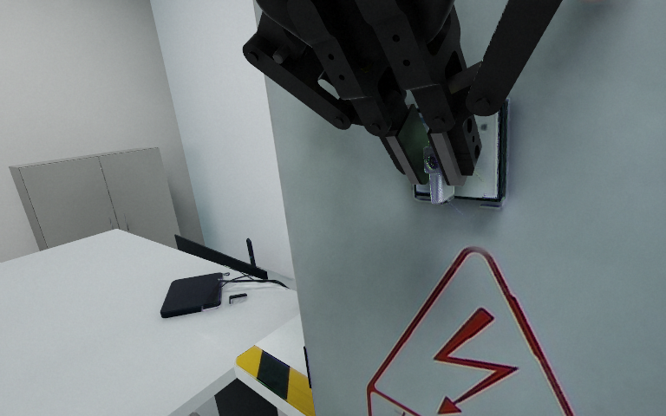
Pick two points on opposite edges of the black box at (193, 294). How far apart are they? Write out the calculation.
Actual size ~ 13.3 cm
Endpoints: (164, 300), (222, 289)
Size in pixels = sqrt((222 - 164)**2 + (300 - 289)**2) = 59 px
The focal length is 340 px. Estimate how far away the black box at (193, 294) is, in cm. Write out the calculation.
Distance = focal length * actual size / size in pixels = 340 * 13.3 / 59 = 76.6 cm
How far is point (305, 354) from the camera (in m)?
0.353
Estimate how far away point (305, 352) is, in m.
0.352
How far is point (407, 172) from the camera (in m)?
0.172
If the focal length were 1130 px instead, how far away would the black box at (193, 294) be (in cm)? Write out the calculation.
Distance = focal length * actual size / size in pixels = 1130 * 13.3 / 59 = 254.7 cm
